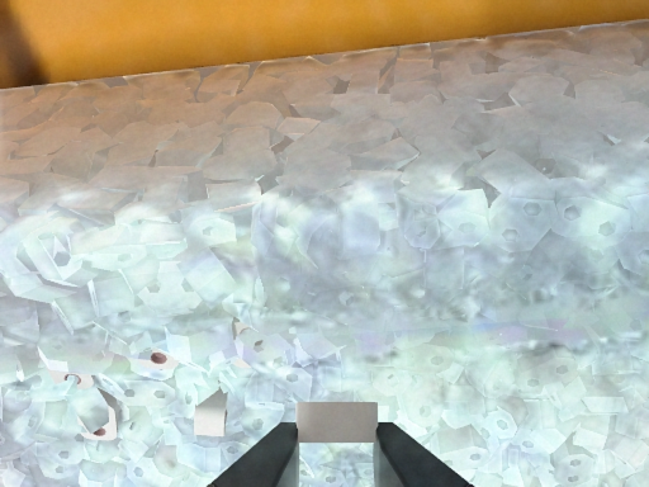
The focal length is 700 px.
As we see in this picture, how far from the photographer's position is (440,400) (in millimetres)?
199

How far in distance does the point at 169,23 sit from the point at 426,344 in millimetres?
127

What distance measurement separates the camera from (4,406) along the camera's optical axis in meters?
0.198

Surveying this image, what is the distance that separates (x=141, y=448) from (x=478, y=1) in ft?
0.559

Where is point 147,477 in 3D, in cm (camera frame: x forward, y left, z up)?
(21.7, 5.5, -7.2)

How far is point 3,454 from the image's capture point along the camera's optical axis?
0.722ft

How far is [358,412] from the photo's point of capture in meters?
0.142

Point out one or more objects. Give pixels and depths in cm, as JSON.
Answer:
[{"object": "small light-grey block", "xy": [346, 419], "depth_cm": 14.2}]

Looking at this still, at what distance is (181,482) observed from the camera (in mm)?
222

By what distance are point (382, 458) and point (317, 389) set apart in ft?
0.226

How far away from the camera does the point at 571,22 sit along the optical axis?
0.719 ft

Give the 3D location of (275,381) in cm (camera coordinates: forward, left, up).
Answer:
(19.0, 1.3, -3.7)

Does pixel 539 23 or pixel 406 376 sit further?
pixel 539 23

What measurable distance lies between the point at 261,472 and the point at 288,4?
149mm

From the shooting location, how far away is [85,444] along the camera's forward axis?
213 mm

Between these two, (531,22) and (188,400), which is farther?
(531,22)

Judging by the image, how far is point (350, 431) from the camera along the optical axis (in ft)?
0.463

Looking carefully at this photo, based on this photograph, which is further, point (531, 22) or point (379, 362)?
point (531, 22)
